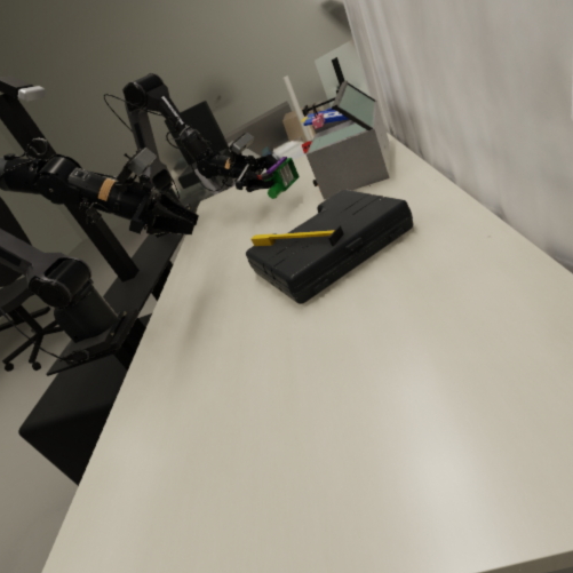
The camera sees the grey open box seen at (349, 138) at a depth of 0.965 metres.
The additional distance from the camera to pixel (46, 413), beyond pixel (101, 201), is 0.527 metres.
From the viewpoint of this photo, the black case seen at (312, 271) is 0.690 metres away.
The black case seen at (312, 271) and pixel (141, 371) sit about 0.359 metres from each other.
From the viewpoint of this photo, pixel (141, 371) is 0.750 metres away.
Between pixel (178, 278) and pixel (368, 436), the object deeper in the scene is pixel (178, 278).
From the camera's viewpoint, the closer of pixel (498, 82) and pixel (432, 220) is pixel (498, 82).
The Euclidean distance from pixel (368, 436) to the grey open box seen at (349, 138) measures 0.725 metres.
